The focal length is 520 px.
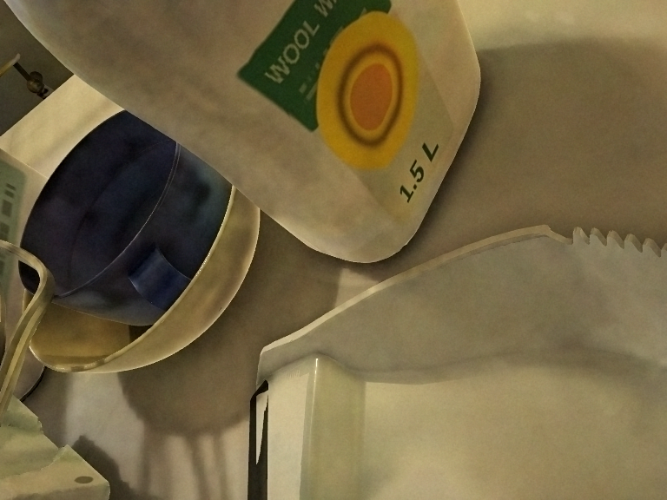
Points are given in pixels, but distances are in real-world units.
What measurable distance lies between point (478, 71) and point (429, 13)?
0.055m

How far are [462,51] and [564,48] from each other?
5.2 cm

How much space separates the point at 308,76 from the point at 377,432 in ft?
0.417

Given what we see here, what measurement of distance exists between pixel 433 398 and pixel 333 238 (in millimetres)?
72

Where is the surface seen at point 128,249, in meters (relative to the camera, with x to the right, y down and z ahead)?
(-0.083, 0.000, 0.213)

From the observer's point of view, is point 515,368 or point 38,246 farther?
point 38,246

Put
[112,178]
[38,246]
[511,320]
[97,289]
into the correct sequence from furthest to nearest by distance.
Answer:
1. [112,178]
2. [38,246]
3. [97,289]
4. [511,320]

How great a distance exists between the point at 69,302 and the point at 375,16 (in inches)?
6.75

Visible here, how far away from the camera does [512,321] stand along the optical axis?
173 millimetres

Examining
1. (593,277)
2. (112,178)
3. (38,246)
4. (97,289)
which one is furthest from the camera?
(112,178)

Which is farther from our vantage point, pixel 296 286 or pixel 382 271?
pixel 296 286

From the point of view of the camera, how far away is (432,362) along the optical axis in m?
0.190

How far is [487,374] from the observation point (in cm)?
18.2

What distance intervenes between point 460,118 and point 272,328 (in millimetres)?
127

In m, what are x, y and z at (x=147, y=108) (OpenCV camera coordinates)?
(-0.054, -0.041, 0.152)

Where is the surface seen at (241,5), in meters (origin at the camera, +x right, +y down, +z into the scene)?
(-0.024, -0.063, 0.136)

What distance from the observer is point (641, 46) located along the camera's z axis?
213 millimetres

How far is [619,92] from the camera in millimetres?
208

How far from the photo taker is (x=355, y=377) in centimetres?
20.7

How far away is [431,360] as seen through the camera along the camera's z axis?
0.190m

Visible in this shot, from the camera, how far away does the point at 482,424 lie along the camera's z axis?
0.176m

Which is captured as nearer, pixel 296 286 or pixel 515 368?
pixel 515 368

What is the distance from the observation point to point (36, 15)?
129 millimetres
